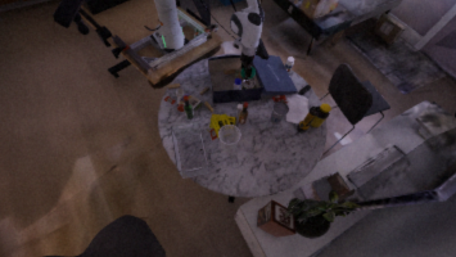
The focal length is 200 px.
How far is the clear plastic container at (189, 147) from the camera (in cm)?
104.5
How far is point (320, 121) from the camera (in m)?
1.204
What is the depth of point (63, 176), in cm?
176.9
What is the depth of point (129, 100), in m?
2.150
